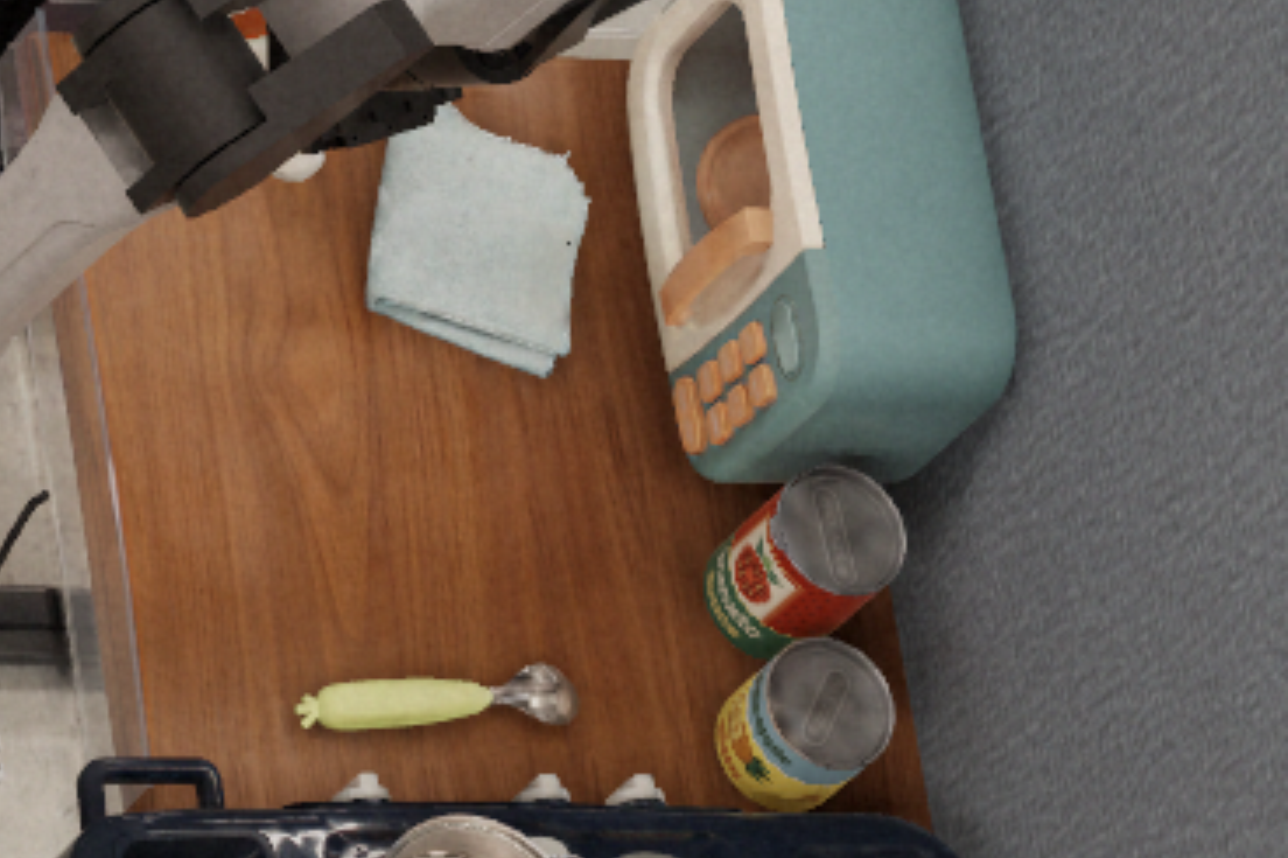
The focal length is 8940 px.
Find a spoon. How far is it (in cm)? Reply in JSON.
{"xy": [376, 698], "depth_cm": 409.7}
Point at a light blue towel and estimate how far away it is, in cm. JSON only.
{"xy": [460, 243], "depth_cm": 421.1}
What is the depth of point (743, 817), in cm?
411.5
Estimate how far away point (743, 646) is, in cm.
419.6
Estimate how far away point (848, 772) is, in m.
4.137
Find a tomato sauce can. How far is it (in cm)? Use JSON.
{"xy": [817, 527], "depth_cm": 415.1}
